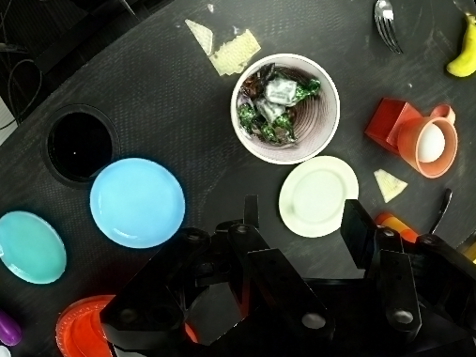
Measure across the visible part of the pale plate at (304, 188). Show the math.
True span ≈ 9.6 cm
Opposite edges: (294, 232), (339, 159)
Apparent span = sqrt((339 - 294)^2 + (232 - 159)^2) = 86 px
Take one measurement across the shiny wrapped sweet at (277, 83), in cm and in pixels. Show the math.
True span ≈ 3.8 cm
Opposite edges: (260, 77), (307, 95)
Apparent span = sqrt((307 - 260)^2 + (95 - 77)^2) = 50 px
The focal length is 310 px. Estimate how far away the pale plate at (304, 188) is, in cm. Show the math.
Depth = focal length * true span / apparent span = 310 * 9.6 / 86 = 34.6 cm
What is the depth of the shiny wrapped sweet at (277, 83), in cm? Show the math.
Depth = focal length * true span / apparent span = 310 * 3.8 / 50 = 23.6 cm
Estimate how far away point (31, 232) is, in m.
0.30
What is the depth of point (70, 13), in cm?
82.6
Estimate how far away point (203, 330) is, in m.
0.39
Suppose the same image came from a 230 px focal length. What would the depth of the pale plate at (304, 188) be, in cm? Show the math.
Depth = focal length * true span / apparent span = 230 * 9.6 / 86 = 25.7 cm
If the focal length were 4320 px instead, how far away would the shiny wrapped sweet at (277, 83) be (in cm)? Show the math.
Depth = focal length * true span / apparent span = 4320 * 3.8 / 50 = 328.3 cm
